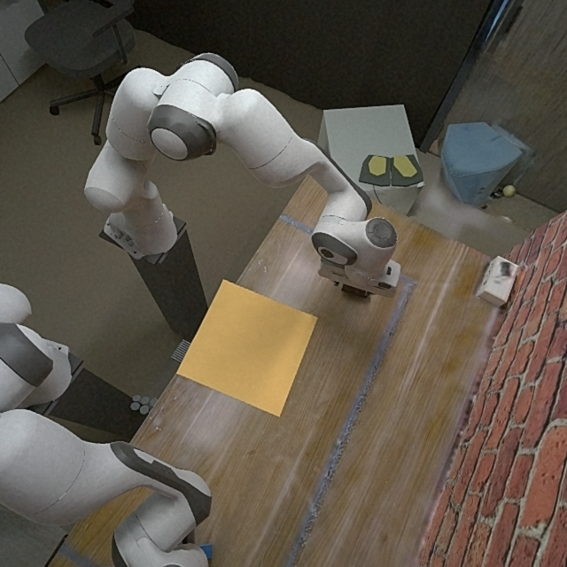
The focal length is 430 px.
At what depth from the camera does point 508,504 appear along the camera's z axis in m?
0.796

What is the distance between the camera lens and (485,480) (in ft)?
2.972

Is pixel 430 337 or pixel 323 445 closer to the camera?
pixel 323 445

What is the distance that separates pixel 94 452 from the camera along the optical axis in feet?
2.005

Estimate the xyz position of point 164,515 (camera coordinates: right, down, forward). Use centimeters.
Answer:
(-20.2, 39.2, 72.1)

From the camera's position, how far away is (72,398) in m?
1.172

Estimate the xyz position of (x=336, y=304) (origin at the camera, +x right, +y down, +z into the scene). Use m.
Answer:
(0.157, 0.062, 1.268)

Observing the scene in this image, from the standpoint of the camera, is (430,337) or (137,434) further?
(430,337)

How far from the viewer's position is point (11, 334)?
0.558 meters

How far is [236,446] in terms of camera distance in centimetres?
109.0

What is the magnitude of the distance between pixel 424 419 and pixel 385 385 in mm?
132

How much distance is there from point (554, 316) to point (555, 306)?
28 mm

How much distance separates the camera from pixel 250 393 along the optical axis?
1.145 metres

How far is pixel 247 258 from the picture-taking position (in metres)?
2.286

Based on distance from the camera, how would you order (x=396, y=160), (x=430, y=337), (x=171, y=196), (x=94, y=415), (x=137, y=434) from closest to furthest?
(x=137, y=434) → (x=430, y=337) → (x=94, y=415) → (x=396, y=160) → (x=171, y=196)

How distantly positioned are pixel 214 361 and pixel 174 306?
550 mm

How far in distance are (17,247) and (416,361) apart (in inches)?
81.94
